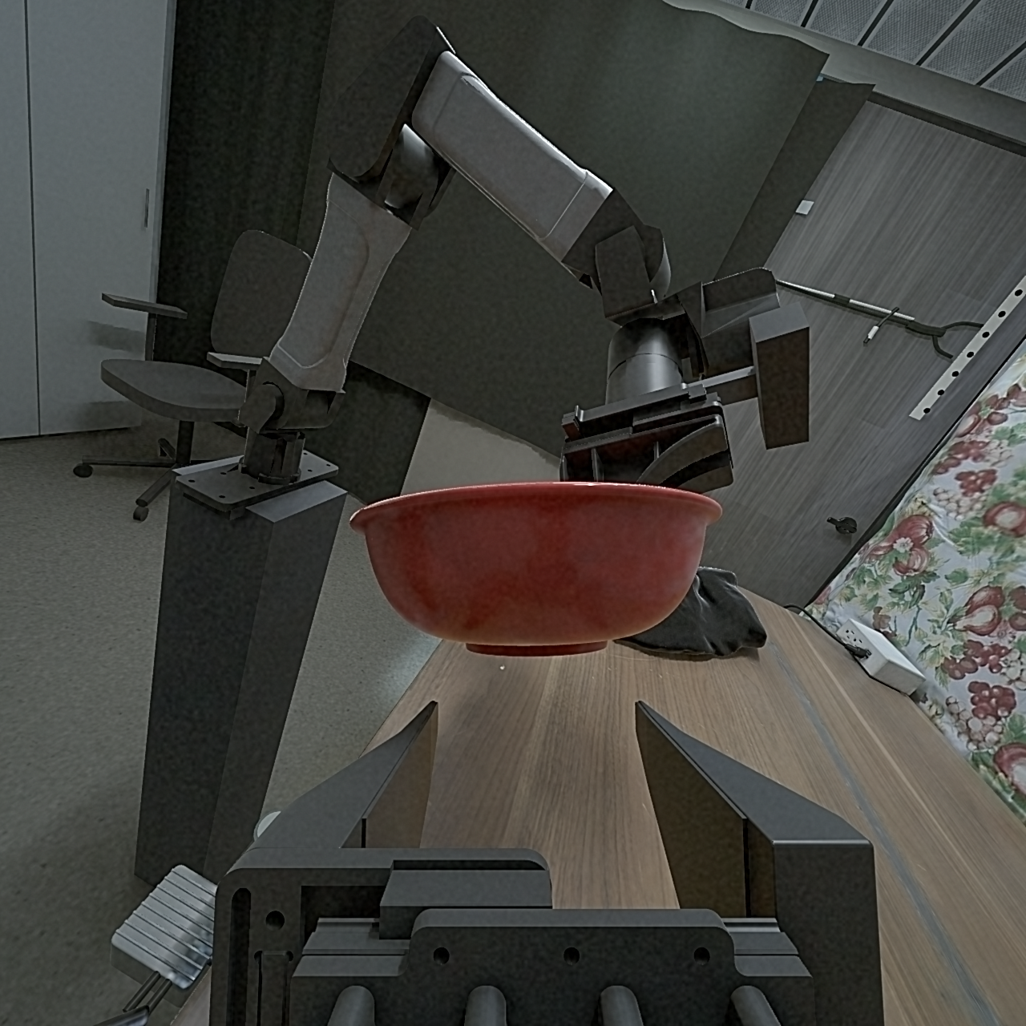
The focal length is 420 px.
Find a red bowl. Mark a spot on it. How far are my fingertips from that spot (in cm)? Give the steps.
Where the fingertips would meet: at (536, 717), depth: about 16.1 cm
Red bowl: at (632, 562), depth: about 13.5 cm
Forward = object depth - fingertip depth = 13.5 - 16.1 = -2.6 cm
Right of the fingertips: about 2.9 cm
Down from the fingertips: about -6.2 cm
Straight-line distance = sqrt(forward^2 + right^2 + down^2) = sqrt((-2.6)^2 + 2.9^2 + (-6.2)^2) = 7.3 cm
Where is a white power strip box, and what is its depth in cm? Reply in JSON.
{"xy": [880, 669], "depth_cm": 73.8}
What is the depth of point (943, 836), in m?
0.45
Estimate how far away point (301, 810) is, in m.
0.09
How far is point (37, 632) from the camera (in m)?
1.13
